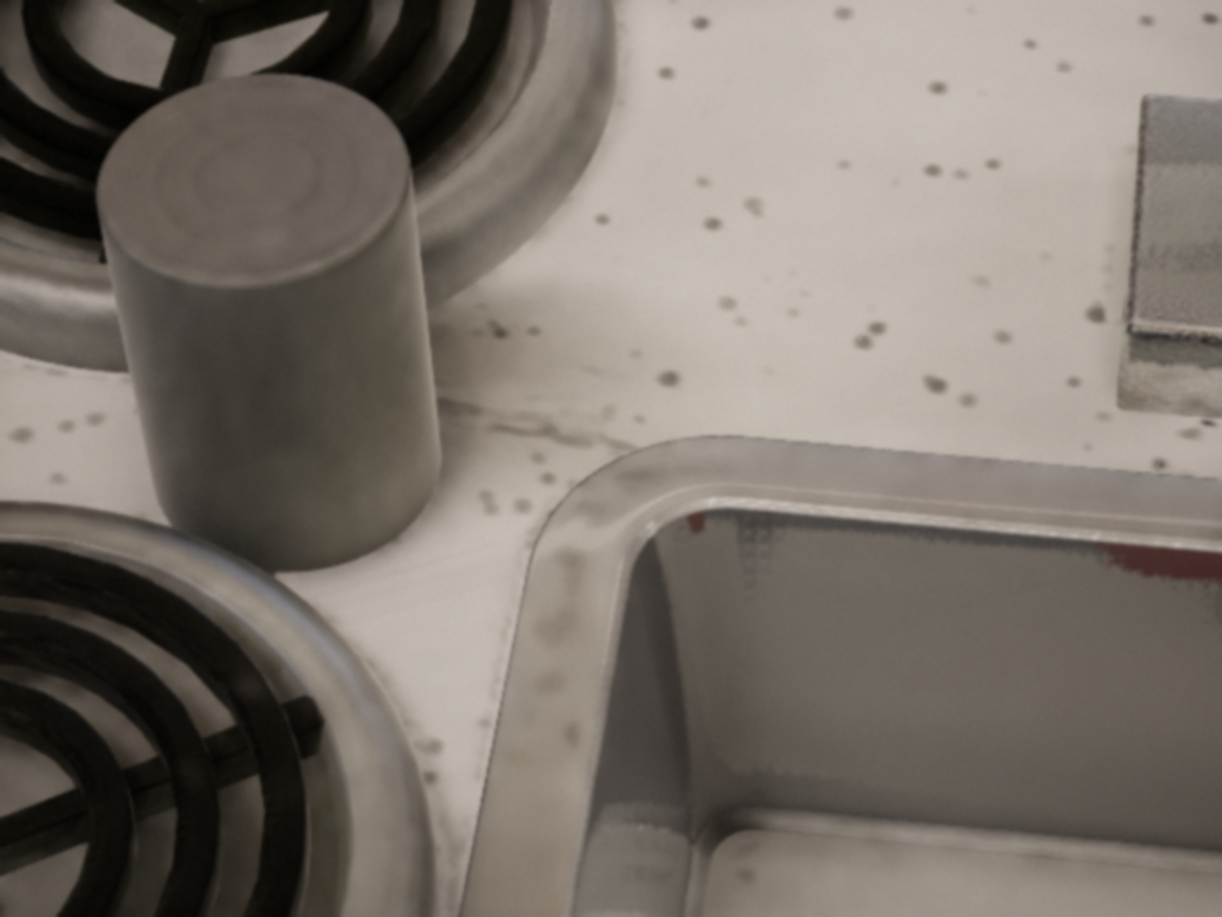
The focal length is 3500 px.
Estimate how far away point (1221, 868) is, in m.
0.552
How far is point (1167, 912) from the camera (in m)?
0.547
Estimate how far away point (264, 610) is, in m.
0.493
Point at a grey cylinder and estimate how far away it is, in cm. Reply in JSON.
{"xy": [287, 199], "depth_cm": 47.6}
